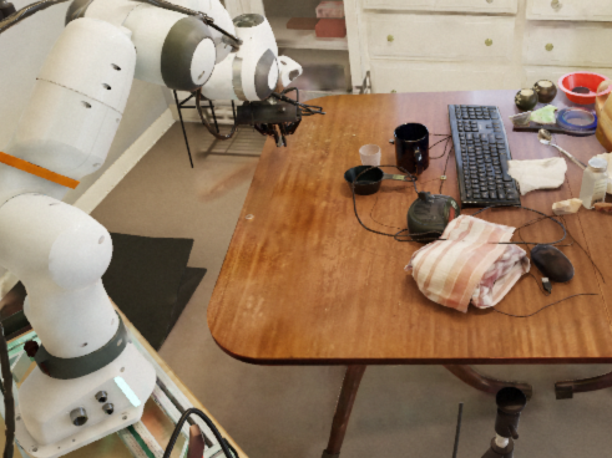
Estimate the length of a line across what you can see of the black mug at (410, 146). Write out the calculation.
Actual size ≈ 12.6 cm
Opposite edges: (410, 122), (412, 174)
Size in the image = sqrt((412 - 410)^2 + (174 - 122)^2) = 52 px
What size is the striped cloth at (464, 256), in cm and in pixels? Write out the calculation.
Actual size ≈ 18.4 cm
Opposite edges: (443, 231), (501, 298)
Size in the image = sqrt((501 - 443)^2 + (298 - 231)^2) = 89 px
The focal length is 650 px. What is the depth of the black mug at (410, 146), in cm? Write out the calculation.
Depth = focal length * actual size / size in the image = 650 * 12.6 / 52 = 157.5 cm
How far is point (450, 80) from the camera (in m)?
2.994
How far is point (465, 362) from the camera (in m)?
1.154
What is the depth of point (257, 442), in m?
1.966
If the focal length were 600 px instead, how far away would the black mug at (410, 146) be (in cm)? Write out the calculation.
Depth = focal length * actual size / size in the image = 600 * 12.6 / 52 = 145.4 cm
